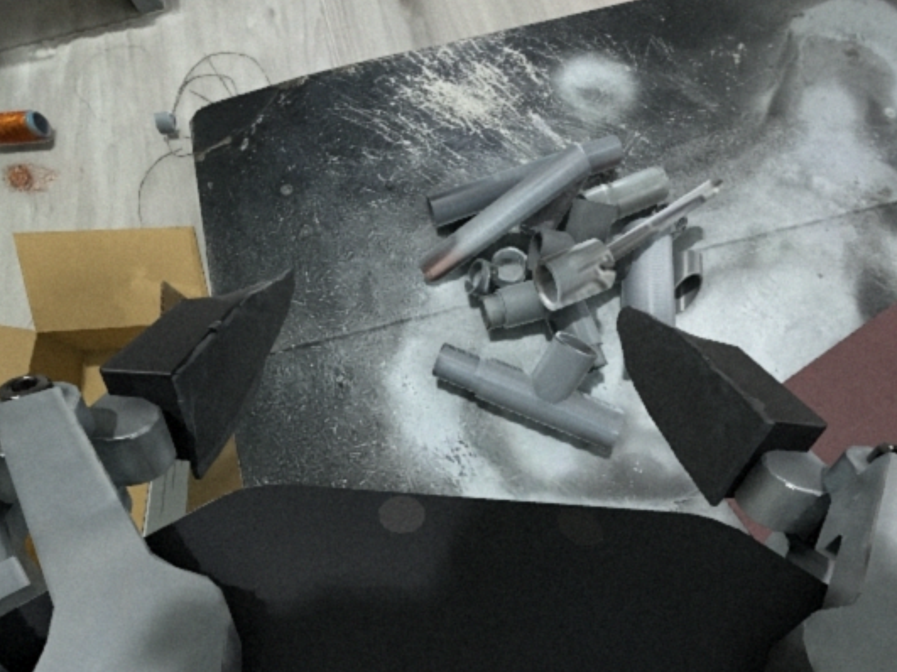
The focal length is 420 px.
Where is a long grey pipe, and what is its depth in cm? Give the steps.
Pixel: (534, 196)
Opposite edges: (424, 275), (585, 154)
Size in pixels = √((585 − 424)² + (275 − 154)²) = 201 px
Physical size ≈ 12.3 cm
Depth = focal length × physical size ÷ size in pixels = 420 × 12.3 ÷ 201 = 25.7 cm
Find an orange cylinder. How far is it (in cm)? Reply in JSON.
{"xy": [26, 120], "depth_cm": 61.1}
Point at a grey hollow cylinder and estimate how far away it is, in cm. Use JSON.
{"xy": [581, 279], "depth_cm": 23.8}
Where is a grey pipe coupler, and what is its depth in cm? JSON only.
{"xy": [656, 188], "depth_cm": 28.7}
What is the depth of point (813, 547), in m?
0.068
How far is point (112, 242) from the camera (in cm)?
47.1
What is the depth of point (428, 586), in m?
0.039
